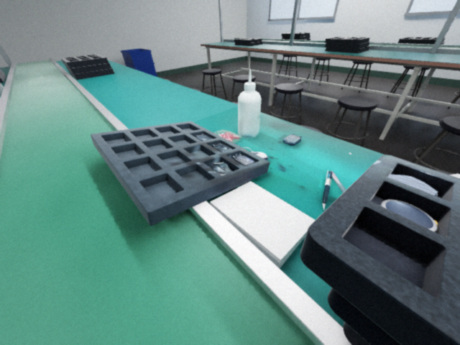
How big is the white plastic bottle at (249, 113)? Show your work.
Physical span ~ 14.0 cm
Opposite edges: (249, 91), (249, 137)
Span in the image = 137 - 91 = 46 px
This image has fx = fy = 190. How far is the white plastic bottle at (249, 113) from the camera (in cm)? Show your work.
Distance = focal length * physical span / span in the image = 190 * 14.0 / 46 = 57.8 cm
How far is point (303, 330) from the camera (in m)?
0.217
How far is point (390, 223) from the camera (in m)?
0.190
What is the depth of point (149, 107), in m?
0.892
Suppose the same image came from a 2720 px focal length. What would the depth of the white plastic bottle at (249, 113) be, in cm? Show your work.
Distance = focal length * physical span / span in the image = 2720 * 14.0 / 46 = 827.8 cm
